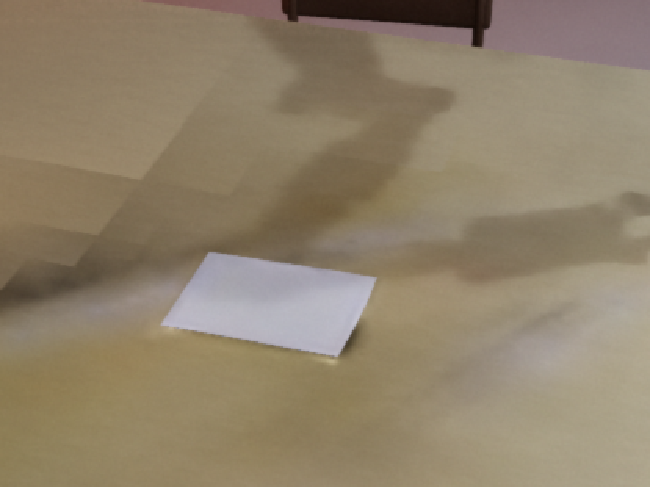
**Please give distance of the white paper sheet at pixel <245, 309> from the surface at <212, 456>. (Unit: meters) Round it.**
0.2 m

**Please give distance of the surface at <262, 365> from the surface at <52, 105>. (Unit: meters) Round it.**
0.6 m

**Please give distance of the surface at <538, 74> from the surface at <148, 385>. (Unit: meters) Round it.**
0.8 m

